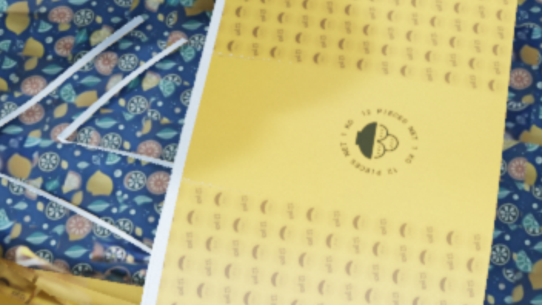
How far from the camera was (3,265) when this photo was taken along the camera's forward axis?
71.04 inches

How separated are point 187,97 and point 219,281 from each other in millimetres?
480

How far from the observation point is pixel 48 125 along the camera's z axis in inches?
78.23

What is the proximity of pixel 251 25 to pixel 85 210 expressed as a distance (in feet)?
1.246

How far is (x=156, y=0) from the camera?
212.2cm

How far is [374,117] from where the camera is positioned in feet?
5.603

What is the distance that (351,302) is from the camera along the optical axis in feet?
5.287

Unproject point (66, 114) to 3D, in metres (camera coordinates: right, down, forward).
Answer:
(-0.313, -0.058, 1.999)

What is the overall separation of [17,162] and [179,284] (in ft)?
1.477

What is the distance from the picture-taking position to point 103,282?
1835 mm

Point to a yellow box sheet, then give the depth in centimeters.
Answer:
(345, 165), 167.0 centimeters

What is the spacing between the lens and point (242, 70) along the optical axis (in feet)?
5.738

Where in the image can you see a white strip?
(60, 79)

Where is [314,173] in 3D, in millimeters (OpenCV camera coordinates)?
(56, 27, 1664)

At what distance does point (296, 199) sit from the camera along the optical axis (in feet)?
5.406
